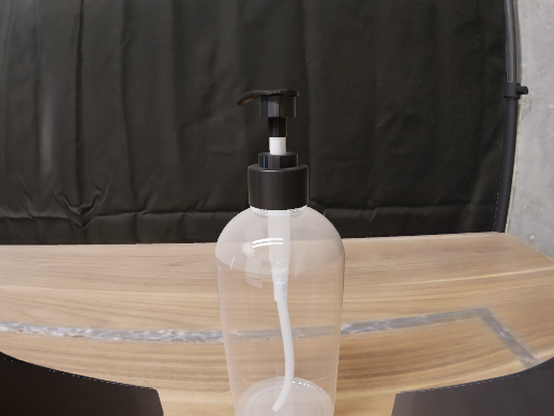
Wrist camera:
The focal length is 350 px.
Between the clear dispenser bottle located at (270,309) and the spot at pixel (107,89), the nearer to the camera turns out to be the clear dispenser bottle located at (270,309).
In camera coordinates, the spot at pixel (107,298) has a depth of 37.6 centimeters.
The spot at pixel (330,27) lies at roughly 48.8 centimeters from the camera.
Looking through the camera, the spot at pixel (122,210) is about 55.1 centimeters away.
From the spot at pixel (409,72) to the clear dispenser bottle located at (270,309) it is 49.0 centimeters.
